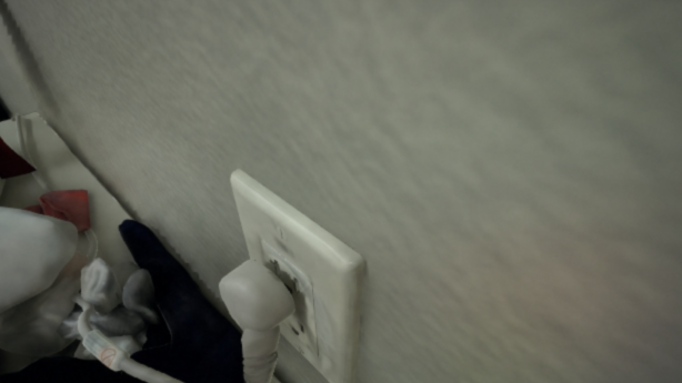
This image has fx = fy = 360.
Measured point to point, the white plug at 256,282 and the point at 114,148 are 0.269 m apart.
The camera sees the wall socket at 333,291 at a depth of 0.134 m.
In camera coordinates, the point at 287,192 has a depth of 0.137 m.
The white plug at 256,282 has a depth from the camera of 0.141 m.
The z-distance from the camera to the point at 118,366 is 0.225 m.
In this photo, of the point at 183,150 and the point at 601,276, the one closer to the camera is the point at 601,276.
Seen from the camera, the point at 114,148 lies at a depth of 0.333 m.
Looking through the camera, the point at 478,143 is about 0.071 m away.
